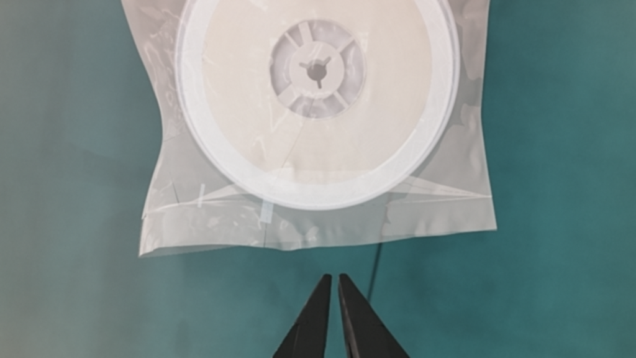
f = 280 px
- end effector lateral offset to the white reel @ (182, 41): left: 9.1 cm
- fingertips nearer the spot at pixel (278, 286) or the spot at pixel (522, 322): the spot at pixel (278, 286)
- range to the white reel @ (182, 41): 17.6 cm
- range to the spot at pixel (174, 357) from gripper tips: 17.3 cm
